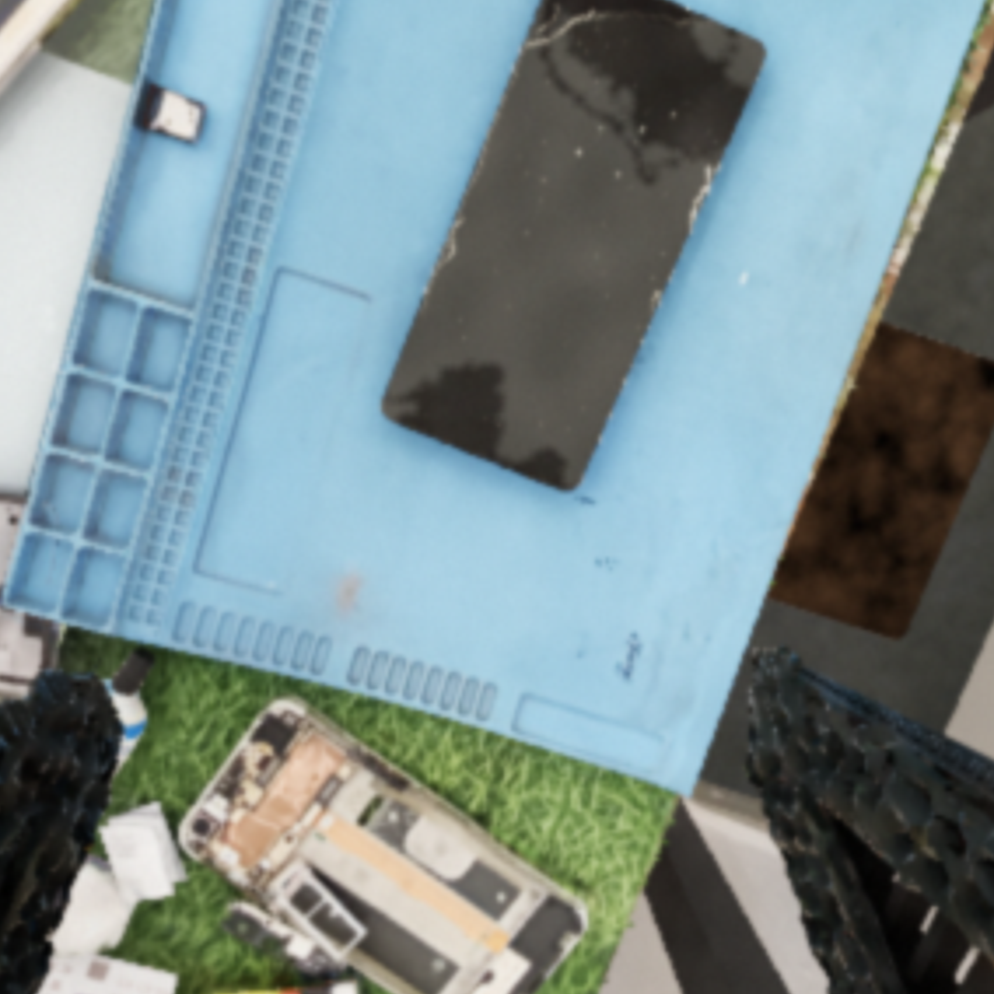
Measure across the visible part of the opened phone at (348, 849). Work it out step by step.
True size ≈ 15.0 cm
Edge pixels: (224, 762), (541, 984)
Size in the image = √((541 − 224)² + (984 − 762)²) = 387 px
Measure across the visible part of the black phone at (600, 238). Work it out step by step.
True size ≈ 7.5 cm
Edge pixels: (465, 182), (675, 269)
Size in the image = √((675 − 465)² + (269 − 182)²) = 227 px
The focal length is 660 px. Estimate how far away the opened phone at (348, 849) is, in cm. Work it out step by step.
Distance from the camera = focal length × true size ÷ size in the image = 660 × 15.0 ÷ 387 = 25.6 cm
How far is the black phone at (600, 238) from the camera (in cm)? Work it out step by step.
Distance from the camera = focal length × true size ÷ size in the image = 660 × 7.5 ÷ 227 = 21.8 cm
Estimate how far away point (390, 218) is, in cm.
22.5
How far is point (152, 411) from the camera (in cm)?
22.6
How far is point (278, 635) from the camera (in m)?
0.238
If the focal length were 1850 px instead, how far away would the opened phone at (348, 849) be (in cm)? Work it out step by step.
Distance from the camera = focal length × true size ÷ size in the image = 1850 × 15.0 ÷ 387 = 71.7 cm
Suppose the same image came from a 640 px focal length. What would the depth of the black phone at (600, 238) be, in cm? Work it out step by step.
Distance from the camera = focal length × true size ÷ size in the image = 640 × 7.5 ÷ 227 = 21.1 cm
